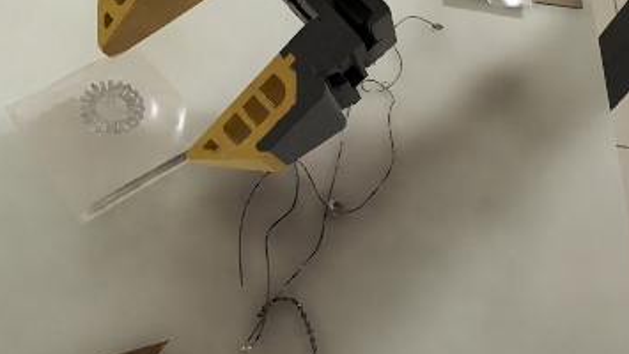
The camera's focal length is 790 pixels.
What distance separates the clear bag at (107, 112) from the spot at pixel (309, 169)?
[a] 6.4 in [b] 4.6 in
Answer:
b
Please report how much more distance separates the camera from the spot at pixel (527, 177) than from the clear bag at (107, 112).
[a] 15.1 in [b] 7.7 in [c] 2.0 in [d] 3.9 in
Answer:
d
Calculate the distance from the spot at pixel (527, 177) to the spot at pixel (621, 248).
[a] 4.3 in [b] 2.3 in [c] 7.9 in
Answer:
b
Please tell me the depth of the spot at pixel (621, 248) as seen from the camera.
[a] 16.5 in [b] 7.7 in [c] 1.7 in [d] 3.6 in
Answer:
a
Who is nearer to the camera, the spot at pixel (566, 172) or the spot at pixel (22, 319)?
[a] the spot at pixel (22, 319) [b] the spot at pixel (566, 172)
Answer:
a
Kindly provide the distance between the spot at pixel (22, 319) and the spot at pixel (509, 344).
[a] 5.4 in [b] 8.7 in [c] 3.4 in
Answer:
b
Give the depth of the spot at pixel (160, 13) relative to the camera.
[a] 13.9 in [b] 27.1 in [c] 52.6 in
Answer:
a
